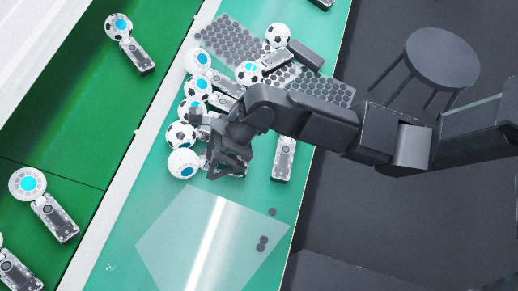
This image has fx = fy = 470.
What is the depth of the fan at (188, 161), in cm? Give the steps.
Real span ≈ 6.2 cm
Edge pixels: (188, 148), (188, 177)
Span in the image = 177 - 148 = 29 px
Distance = focal length · real span / span in the image = 470 · 6.2 / 29 = 100.5 cm
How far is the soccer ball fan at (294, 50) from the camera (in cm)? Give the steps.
Real span ≈ 17.2 cm
Edge pixels: (268, 27), (318, 71)
Span in the image = √((318 - 268)² + (71 - 27)²) = 67 px
Distance = focal length · real span / span in the image = 470 · 17.2 / 67 = 120.7 cm
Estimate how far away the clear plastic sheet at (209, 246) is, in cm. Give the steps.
Real span ≈ 22.4 cm
Edge pixels: (163, 211), (250, 278)
Span in the image = √((250 - 163)² + (278 - 211)²) = 110 px
Distance = focal length · real span / span in the image = 470 · 22.4 / 110 = 95.7 cm
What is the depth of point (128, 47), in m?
1.129
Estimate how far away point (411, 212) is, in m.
1.937
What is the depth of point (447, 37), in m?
1.833
